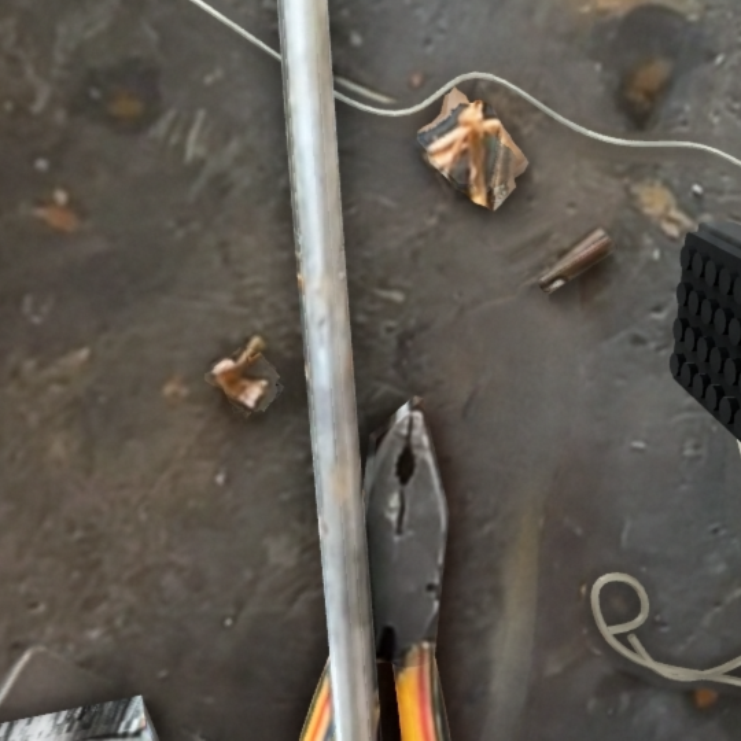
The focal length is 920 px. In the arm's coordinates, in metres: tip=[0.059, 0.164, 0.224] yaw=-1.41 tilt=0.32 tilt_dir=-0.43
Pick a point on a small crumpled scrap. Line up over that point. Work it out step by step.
Small crumpled scrap: pixel (255, 389)
Spot straight below the gripper: (234, 289)
Error right in the image ~ 0.005 m
Error up in the image ~ -0.029 m
Image right, in the arm's axes = (cos(yaw), sin(yaw)) = (cos(-1.41), sin(-1.41)) = (0.160, -0.987)
Image up, in the arm's axes = (-sin(yaw), cos(yaw)) = (0.987, 0.160)
Move = error right * image right + error up * image up = 0.005 * (0.160, -0.987) + (-0.029) * (0.987, 0.160) = (-0.028, -0.010) m
Goal = tip + move = (0.059, 0.164) + (-0.028, -0.010) = (0.031, 0.154) m
Distance to move = sqrt((-0.028)**2 + (-0.010)**2) = 0.030 m
Lined up already (within 0.02 m)? 0.030 >= 0.02, so no
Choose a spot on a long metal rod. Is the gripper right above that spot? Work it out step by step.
Long metal rod: pixel (316, 172)
Spot straight below the gripper: (234, 289)
Error right in the image ~ 0.022 m
Error up in the image ~ 0.032 m
Image right, in the arm's axes = (cos(yaw), sin(yaw)) = (cos(-1.41), sin(-1.41)) = (0.160, -0.987)
Image up, in the arm's axes = (-sin(yaw), cos(yaw)) = (0.987, 0.160)
Move = error right * image right + error up * image up = 0.022 * (0.160, -0.987) + 0.032 * (0.987, 0.160) = (0.035, -0.017) m
Goal = tip + move = (0.059, 0.164) + (0.035, -0.017) = (0.094, 0.147) m
Distance to move = sqrt(0.035**2 + (-0.017)**2) = 0.039 m
Lined up (within 0.02 m)? 0.039 >= 0.02, so no
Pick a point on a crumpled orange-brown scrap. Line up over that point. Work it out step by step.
Crumpled orange-brown scrap: pixel (471, 162)
Spot straight below the gripper: (234, 289)
Error right in the image ~ 0.074 m
Error up in the image ~ 0.037 m
Image right, in the arm's axes = (cos(yaw), sin(yaw)) = (cos(-1.41), sin(-1.41)) = (0.160, -0.987)
Image up, in the arm's axes = (-sin(yaw), cos(yaw)) = (0.987, 0.160)
Move = error right * image right + error up * image up = 0.074 * (0.160, -0.987) + 0.037 * (0.987, 0.160) = (0.048, -0.067) m
Goal = tip + move = (0.059, 0.164) + (0.048, -0.067) = (0.107, 0.097) m
Distance to move = sqrt(0.048**2 + (-0.067)**2) = 0.082 m
Lined up already (within 0.02 m)? 0.082 >= 0.02, so no
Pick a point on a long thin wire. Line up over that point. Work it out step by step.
Long thin wire: pixel (609, 139)
Spot straight below the gripper: (234, 289)
Error right in the image ~ 0.122 m
Error up in the image ~ 0.045 m
Image right, in the arm's axes = (cos(yaw), sin(yaw)) = (cos(-1.41), sin(-1.41)) = (0.160, -0.987)
Image up, in the arm's axes = (-sin(yaw), cos(yaw)) = (0.987, 0.160)
Move = error right * image right + error up * image up = 0.122 * (0.160, -0.987) + 0.045 * (0.987, 0.160) = (0.064, -0.113) m
Goal = tip + move = (0.059, 0.164) + (0.064, -0.113) = (0.123, 0.051) m
Distance to move = sqrt(0.064**2 + (-0.113)**2) = 0.130 m
Lined up already (within 0.02 m)? 0.130 >= 0.02, so no
